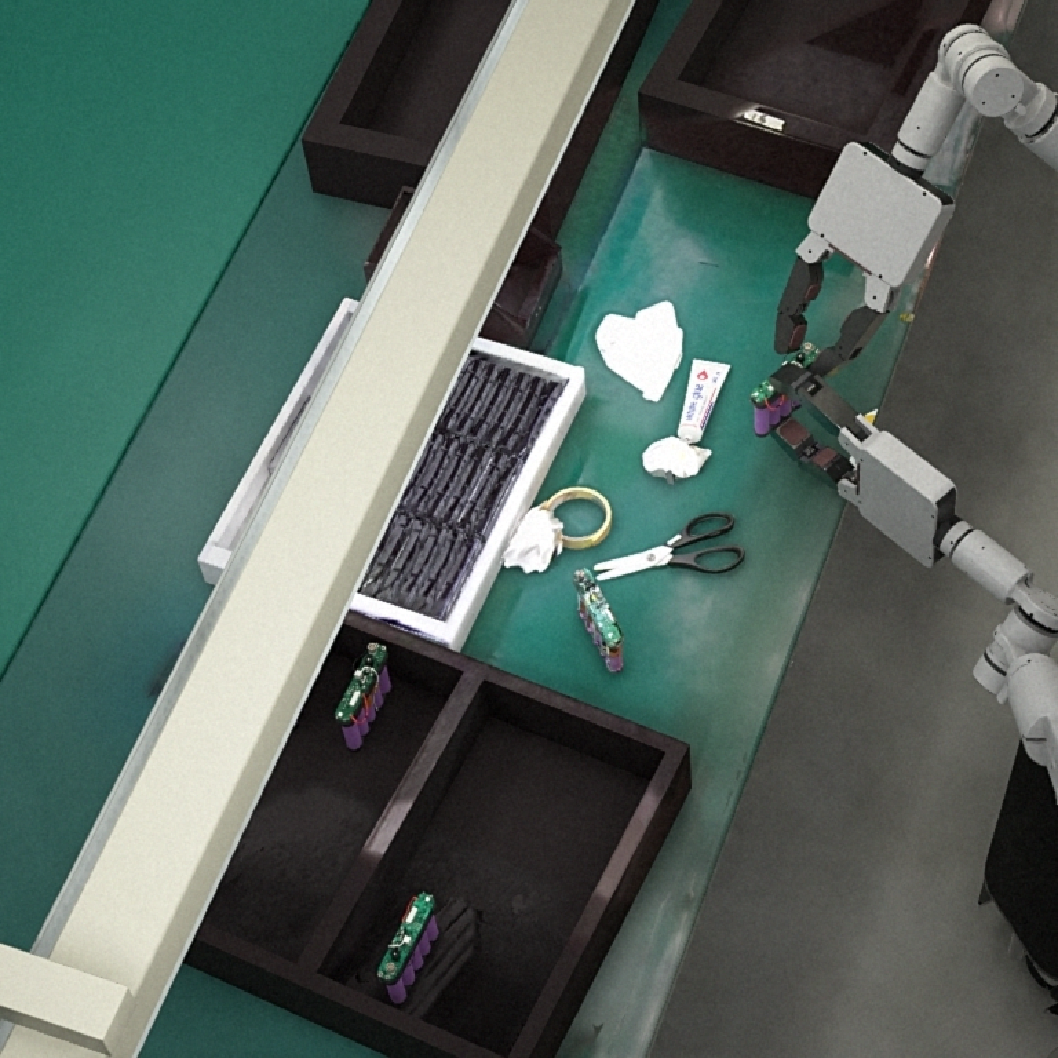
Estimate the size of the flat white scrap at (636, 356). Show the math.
Actual size ≈ 10.7 cm
Edge pixels: (606, 364), (681, 345)
Apparent size = √((681 - 606)² + (364 - 345)²) = 77 px
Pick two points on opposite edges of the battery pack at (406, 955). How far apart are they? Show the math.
Actual size ≈ 11.7 cm
Edge pixels: (388, 993), (434, 901)
Apparent size = √((434 - 388)² + (993 - 901)²) = 103 px
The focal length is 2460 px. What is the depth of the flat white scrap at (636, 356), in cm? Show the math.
Depth = focal length · actual size / apparent size = 2460 · 10.7 / 77 = 341.8 cm
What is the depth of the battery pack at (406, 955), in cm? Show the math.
Depth = focal length · actual size / apparent size = 2460 · 11.7 / 103 = 279.4 cm
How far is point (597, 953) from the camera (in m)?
2.845
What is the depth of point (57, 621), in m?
3.206
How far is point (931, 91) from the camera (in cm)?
296.6
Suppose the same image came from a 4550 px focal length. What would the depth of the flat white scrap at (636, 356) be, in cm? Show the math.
Depth = focal length · actual size / apparent size = 4550 · 10.7 / 77 = 632.3 cm
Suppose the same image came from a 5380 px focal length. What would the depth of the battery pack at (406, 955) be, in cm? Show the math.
Depth = focal length · actual size / apparent size = 5380 · 11.7 / 103 = 611.1 cm
